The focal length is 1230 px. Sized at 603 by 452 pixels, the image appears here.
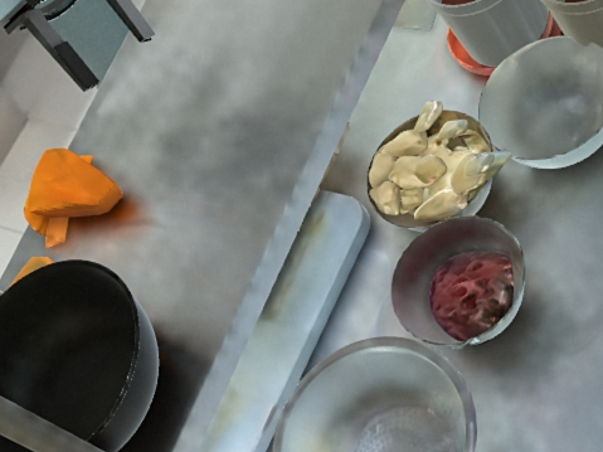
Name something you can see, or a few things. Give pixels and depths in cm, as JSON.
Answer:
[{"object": "empty small steel bowl", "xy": [544, 103], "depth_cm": 159.9}]

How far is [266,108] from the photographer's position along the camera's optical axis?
1169 mm

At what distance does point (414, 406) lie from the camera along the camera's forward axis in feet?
4.782

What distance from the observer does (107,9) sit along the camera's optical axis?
2222 mm

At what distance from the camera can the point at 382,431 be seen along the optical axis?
146.2cm

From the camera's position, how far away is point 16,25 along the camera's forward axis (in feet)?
3.944

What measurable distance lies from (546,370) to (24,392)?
2.013ft

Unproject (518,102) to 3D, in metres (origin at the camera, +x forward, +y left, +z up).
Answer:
(1.604, -0.282, 0.161)

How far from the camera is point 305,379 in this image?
4.776ft

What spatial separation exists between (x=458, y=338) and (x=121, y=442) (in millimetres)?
548

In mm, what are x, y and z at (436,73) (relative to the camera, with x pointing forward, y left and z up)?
(1711, -187, 212)

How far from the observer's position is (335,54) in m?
1.158

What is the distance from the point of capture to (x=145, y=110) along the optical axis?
4.097 feet
